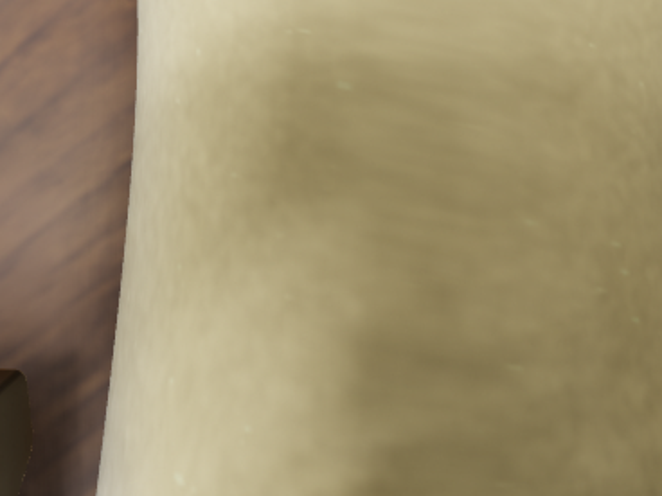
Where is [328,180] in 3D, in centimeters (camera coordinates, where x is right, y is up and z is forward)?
(0.0, 0.8, 11.1)

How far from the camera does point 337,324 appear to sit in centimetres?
10.8

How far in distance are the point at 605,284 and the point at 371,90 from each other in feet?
0.12

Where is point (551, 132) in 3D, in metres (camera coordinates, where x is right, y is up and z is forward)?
(0.026, 0.014, 0.112)

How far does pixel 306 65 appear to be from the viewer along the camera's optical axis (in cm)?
11.4

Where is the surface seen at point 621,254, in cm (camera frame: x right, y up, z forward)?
(3.3, -0.1, 11.0)

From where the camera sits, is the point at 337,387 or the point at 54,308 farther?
the point at 54,308

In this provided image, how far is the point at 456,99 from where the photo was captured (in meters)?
0.11

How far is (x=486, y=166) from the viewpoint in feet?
0.36

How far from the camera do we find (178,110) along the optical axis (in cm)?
11.4

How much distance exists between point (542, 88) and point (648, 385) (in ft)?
0.12

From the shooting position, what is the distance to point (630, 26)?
0.12 meters

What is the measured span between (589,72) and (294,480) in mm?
59

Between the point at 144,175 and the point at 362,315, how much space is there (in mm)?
32

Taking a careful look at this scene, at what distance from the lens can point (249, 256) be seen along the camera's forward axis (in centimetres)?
11.0

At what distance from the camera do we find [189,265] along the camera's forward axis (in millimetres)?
110

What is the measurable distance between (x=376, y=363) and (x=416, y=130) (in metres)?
0.03

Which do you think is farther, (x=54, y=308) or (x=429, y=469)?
(x=54, y=308)

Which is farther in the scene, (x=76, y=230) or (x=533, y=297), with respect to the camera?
(x=76, y=230)

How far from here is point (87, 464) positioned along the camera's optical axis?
0.405 ft
